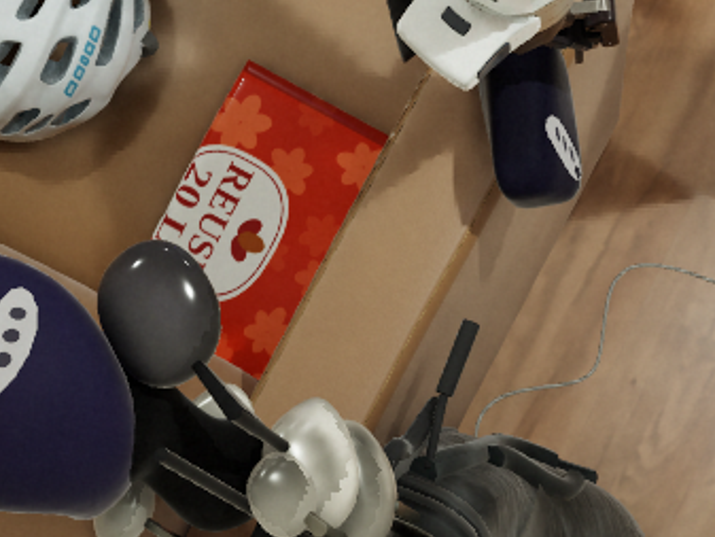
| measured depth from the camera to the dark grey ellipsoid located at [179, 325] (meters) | 0.92 |
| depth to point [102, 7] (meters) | 1.43 |
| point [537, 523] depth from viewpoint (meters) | 1.33 |
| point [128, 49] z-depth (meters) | 1.47 |
